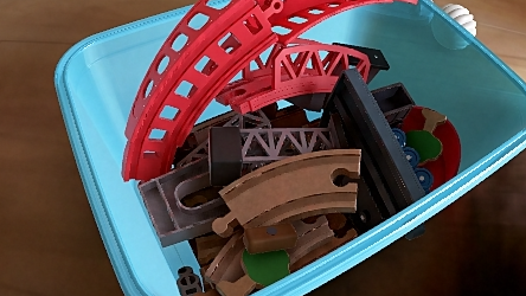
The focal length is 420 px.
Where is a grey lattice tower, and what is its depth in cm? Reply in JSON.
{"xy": [229, 147], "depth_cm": 28.6}
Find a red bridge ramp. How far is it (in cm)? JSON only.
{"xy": [224, 20], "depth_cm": 27.3}
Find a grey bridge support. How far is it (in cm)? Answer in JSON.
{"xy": [168, 205], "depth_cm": 29.1}
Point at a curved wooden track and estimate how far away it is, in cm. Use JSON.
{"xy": [280, 203], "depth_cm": 26.6}
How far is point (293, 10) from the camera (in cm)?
32.8
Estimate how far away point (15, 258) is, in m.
0.310
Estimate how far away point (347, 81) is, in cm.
29.7
